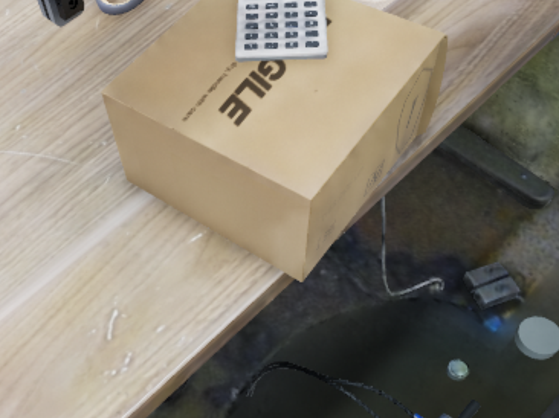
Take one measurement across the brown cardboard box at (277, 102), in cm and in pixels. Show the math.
Actual span ≈ 17.2 cm
Edge pixels: (162, 35), (390, 168)
Span in pixels = √((390 - 162)² + (168 - 35)²) = 264 px
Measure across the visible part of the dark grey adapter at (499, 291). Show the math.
Actual span ≈ 8.5 cm
Edge pixels: (476, 300), (517, 285)
Span in pixels = √((517 - 476)² + (300 - 285)²) = 44 px
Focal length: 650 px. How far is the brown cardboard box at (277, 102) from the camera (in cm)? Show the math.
Depth = focal length · actual span / span in pixels = 650 · 17.2 / 264 = 42.3 cm
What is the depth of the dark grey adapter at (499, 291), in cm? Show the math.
Depth = focal length · actual span / span in pixels = 650 · 8.5 / 44 = 125.6 cm
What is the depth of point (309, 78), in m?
0.382
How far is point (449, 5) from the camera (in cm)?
53.4
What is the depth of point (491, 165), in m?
1.467
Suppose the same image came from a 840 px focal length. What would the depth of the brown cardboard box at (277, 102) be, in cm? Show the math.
Depth = focal length · actual span / span in pixels = 840 · 17.2 / 264 = 54.7 cm
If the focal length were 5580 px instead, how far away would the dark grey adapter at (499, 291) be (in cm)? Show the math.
Depth = focal length · actual span / span in pixels = 5580 · 8.5 / 44 = 1078.0 cm
